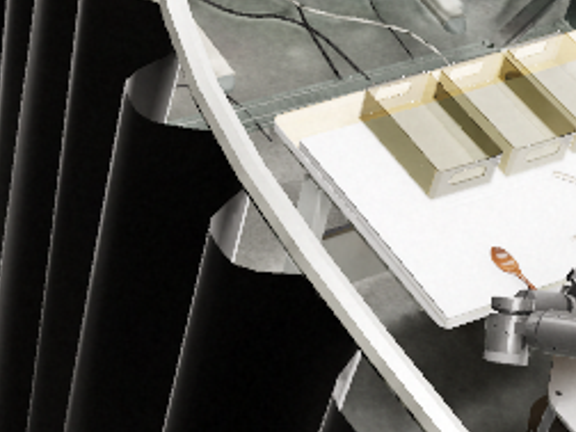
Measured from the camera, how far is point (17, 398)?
229.8 centimetres

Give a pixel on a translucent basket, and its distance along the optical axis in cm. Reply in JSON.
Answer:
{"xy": [426, 136], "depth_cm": 379.4}

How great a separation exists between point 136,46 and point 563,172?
7.361ft

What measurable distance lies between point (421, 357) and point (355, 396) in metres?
0.20

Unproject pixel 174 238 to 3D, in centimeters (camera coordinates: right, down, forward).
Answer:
(-9.3, 1.9, 160.1)

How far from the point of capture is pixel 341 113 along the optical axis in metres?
3.83

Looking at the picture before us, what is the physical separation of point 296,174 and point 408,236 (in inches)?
42.05

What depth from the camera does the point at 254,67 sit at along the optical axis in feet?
15.99

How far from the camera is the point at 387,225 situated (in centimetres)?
359.0

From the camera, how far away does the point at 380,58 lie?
4.98 meters

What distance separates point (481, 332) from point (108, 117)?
2.72 m

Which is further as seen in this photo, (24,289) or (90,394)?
(24,289)

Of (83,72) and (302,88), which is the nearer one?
(83,72)

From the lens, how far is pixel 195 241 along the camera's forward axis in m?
1.60

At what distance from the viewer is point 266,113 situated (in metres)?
4.73

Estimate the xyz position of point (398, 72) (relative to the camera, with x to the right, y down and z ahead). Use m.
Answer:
(0.277, -0.360, 4.919)

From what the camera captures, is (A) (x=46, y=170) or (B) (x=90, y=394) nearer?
(B) (x=90, y=394)

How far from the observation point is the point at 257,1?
5066 millimetres
